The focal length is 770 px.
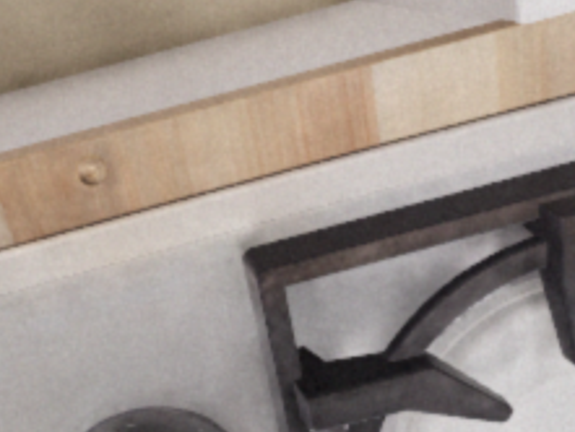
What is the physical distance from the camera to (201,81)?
0.680ft

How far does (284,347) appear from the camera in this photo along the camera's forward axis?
0.559 ft

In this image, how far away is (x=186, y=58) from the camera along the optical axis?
0.806 feet

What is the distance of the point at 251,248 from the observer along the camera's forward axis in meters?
0.173

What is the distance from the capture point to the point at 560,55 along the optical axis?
19.4cm

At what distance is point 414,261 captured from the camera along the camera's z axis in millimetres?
187

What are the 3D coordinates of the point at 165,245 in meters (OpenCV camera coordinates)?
(-0.027, 0.007, 0.168)

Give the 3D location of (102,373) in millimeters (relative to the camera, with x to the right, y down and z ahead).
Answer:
(-43, 37, 173)

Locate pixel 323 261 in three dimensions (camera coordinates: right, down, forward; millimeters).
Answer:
(7, 10, 166)

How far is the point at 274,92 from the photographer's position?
17.7 cm

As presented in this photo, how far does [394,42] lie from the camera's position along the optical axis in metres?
0.203

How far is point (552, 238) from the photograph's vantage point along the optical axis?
17.5 cm
